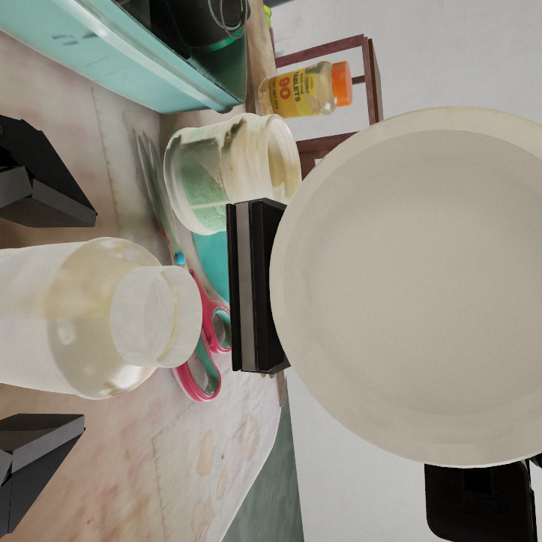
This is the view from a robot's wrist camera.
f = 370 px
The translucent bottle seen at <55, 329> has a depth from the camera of 11.3 cm.
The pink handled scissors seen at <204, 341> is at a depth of 29.5 cm.
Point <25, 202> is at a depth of 11.5 cm.
